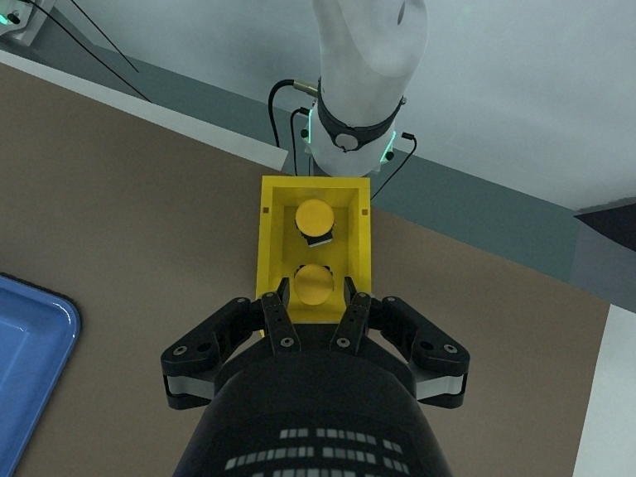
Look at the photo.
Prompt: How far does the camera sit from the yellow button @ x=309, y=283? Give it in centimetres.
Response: Approximately 19.6 cm.

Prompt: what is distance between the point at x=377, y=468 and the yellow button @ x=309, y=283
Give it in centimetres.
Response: 16.4 cm

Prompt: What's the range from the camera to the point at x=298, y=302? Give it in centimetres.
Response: It's roughly 26.0 cm from the lens.

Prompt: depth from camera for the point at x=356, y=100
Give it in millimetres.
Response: It's about 230 mm away.

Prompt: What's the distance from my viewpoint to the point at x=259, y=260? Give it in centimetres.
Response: Estimated at 19.5 cm.

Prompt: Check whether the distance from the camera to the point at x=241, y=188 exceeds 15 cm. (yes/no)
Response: Yes

